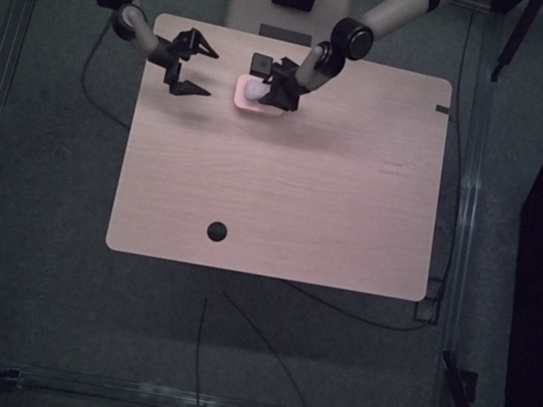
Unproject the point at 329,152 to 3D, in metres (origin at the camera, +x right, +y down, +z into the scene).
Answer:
(0.149, -0.131, 0.931)

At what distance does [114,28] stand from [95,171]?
856mm

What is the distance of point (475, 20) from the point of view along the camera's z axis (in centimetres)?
172.2

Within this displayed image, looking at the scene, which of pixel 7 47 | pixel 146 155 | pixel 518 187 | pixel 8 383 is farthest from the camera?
pixel 518 187

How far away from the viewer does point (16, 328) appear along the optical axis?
137.1 centimetres

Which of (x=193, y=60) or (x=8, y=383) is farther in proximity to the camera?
(x=8, y=383)

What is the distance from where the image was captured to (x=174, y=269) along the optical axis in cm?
145.8

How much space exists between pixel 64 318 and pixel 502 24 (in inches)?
90.67

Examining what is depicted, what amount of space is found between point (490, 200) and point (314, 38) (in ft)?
3.489

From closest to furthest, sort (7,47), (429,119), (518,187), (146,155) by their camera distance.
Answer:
(146,155)
(429,119)
(7,47)
(518,187)

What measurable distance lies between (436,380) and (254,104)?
138.1cm

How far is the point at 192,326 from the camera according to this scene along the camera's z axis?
1.447 metres

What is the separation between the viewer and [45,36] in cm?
148.0

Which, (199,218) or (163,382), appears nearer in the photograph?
(199,218)

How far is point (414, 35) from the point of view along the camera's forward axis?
167.7cm

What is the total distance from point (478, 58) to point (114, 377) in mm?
2096

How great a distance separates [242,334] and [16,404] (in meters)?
0.861

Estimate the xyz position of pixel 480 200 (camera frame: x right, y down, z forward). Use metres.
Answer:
(0.942, -0.013, 1.642)

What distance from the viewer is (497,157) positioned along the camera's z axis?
1671 millimetres

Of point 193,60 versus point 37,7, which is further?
point 37,7

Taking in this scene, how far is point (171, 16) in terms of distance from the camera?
2.997ft

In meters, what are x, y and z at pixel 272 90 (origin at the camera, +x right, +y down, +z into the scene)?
(0.002, -0.245, 0.791)

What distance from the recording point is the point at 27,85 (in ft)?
4.772
